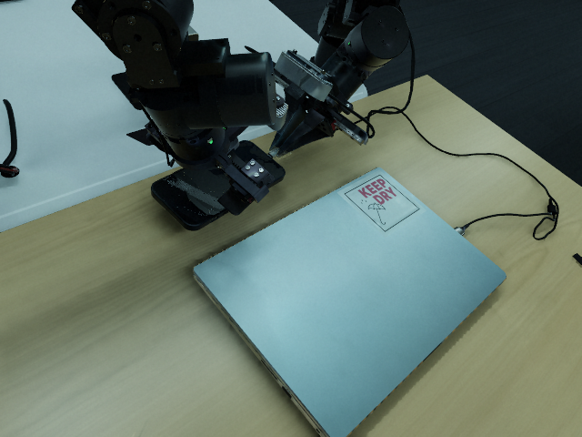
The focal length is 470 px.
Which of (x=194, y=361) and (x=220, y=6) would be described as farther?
(x=220, y=6)

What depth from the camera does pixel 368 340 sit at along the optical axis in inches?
19.15

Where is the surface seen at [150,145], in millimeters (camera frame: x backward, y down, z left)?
(-640, -100, 193)

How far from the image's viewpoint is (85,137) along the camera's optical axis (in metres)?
0.62

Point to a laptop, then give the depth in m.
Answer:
(319, 284), 0.520 m

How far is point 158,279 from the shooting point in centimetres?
50.7

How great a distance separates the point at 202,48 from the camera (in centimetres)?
38.3

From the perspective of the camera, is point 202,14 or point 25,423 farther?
point 202,14

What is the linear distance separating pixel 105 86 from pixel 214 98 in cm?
39.4

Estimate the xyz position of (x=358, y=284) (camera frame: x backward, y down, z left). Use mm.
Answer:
(-532, 75, -77)

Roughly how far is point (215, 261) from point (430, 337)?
24.8 cm

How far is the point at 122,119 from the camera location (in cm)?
65.9

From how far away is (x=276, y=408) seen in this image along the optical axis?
445mm

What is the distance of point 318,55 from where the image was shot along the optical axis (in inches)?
31.57

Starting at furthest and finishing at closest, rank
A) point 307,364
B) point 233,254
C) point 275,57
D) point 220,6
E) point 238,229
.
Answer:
1. point 220,6
2. point 275,57
3. point 238,229
4. point 233,254
5. point 307,364

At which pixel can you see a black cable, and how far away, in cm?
(553,208), 72.0 cm

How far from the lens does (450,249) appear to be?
0.60 metres

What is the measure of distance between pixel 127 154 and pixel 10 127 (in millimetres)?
146

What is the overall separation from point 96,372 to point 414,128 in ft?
2.00
